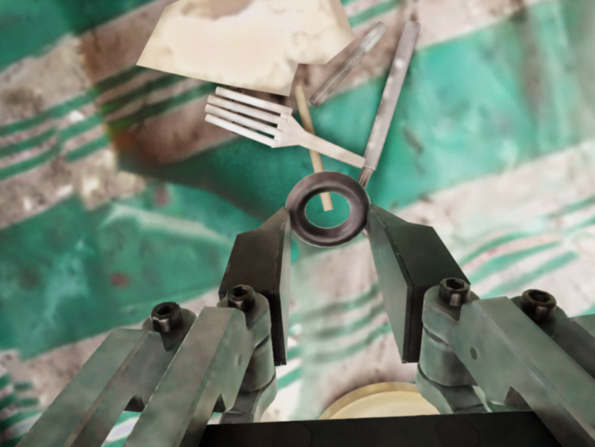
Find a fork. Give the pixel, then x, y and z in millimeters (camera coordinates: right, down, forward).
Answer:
(287,136), at (-5, -47, 219)

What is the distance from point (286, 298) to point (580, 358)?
61 mm

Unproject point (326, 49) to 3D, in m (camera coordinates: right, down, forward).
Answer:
(0.016, -0.097, 0.224)

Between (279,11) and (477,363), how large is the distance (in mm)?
214

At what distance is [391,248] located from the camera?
0.10 meters

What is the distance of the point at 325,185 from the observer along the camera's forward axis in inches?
4.98

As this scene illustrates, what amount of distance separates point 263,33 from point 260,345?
19.2cm

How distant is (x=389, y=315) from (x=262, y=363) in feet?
0.13

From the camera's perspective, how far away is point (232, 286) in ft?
0.27

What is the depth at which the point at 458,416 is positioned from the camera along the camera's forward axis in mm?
50

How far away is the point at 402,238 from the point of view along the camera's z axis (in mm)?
98

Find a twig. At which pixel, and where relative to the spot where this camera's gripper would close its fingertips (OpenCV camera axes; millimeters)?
(306, 117), offset (-5, -56, 88)

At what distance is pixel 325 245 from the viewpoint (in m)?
0.14

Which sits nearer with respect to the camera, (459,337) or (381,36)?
(459,337)

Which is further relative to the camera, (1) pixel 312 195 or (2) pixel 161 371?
(1) pixel 312 195

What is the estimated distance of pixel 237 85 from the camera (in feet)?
0.71

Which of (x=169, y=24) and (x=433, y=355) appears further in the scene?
(x=169, y=24)

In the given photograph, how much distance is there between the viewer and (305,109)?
8.90 inches

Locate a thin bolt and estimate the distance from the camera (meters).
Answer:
(323, 94), 0.224 meters

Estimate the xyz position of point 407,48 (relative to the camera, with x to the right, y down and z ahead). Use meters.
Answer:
(0.061, -0.097, 0.223)

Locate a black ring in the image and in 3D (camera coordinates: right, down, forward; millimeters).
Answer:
(294,200), at (-1, -7, 130)
